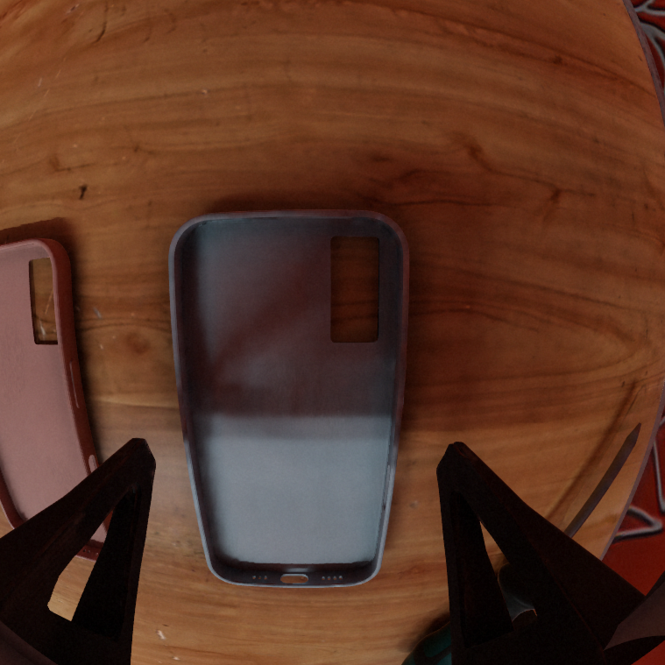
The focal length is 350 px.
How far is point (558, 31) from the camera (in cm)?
9.0
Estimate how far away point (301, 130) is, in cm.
10.6
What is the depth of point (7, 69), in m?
0.095
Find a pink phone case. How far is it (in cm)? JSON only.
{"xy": [40, 399], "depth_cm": 12.2}
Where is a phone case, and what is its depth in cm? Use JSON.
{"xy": [310, 500], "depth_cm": 12.8}
